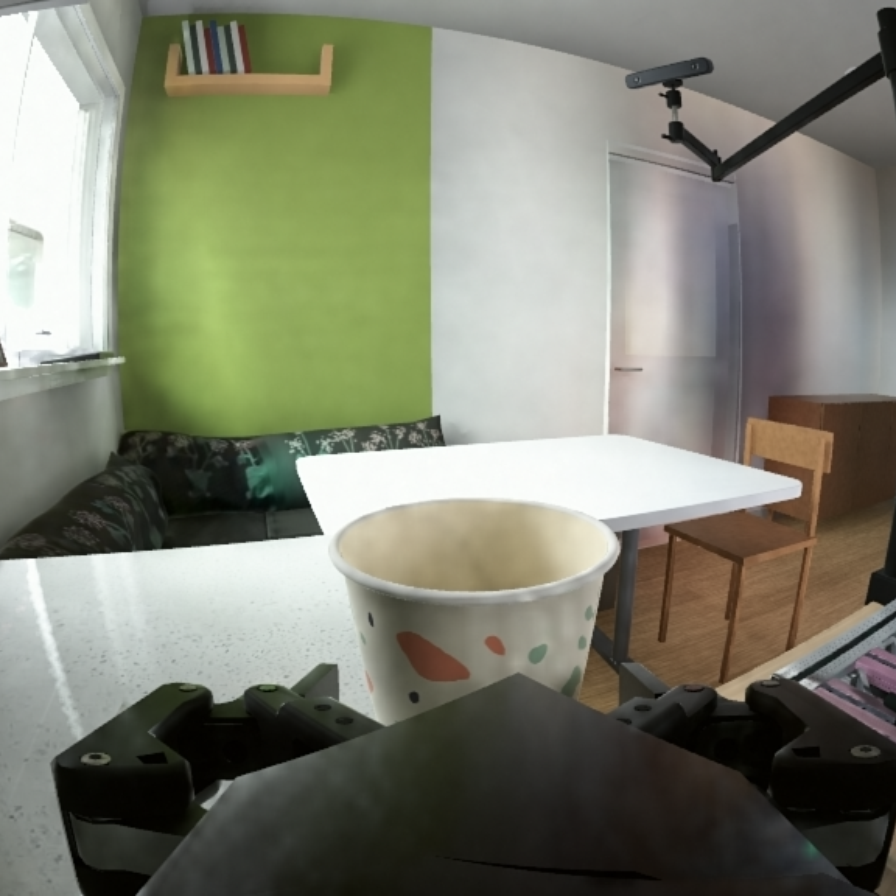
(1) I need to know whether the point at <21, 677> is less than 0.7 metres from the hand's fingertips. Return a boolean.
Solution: True
